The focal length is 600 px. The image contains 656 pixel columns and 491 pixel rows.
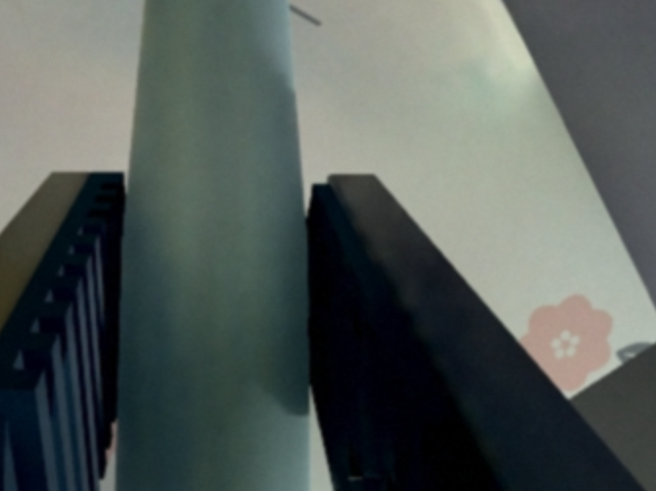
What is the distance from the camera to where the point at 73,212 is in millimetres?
56

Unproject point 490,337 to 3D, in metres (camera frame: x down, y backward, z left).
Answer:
(0.006, -0.045, -0.010)

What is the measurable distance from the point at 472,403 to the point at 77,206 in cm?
4.1

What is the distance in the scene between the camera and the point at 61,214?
0.056 m

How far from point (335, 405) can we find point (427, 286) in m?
0.015

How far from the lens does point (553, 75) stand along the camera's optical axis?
54.1 centimetres

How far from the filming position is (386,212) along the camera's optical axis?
6.4cm

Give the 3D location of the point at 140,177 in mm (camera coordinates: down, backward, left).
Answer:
(-8, -65, 21)

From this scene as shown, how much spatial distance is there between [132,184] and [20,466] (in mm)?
37

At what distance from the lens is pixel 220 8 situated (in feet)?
0.217

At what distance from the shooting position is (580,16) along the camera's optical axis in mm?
472

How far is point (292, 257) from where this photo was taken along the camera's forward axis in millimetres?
67

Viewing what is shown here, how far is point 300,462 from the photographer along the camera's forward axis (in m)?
0.065

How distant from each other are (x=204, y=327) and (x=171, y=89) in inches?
1.05

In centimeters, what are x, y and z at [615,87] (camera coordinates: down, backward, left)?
(-11.9, -49.3, -20.4)

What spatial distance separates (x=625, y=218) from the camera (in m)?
0.594
